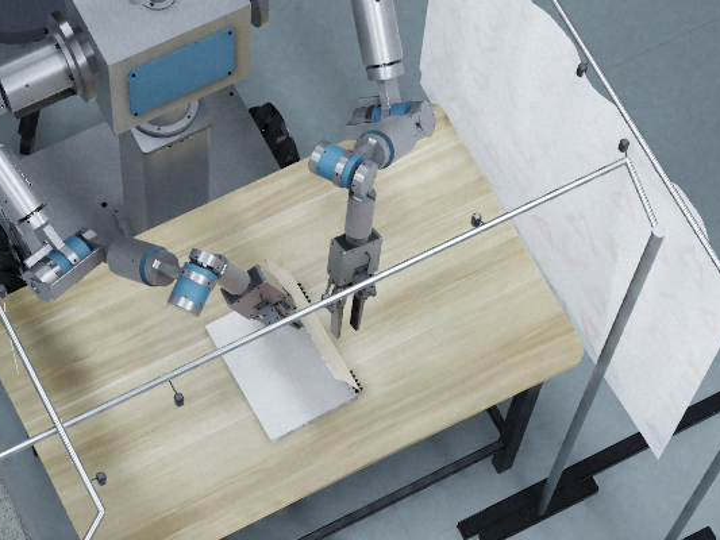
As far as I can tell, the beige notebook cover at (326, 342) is 15 feet from the camera.
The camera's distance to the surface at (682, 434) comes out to 18 feet.
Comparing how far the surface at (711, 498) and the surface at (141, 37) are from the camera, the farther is the surface at (711, 498).
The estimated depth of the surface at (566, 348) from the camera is 15 feet.
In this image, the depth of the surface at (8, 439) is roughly 17 feet.
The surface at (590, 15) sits 19 feet from the camera.
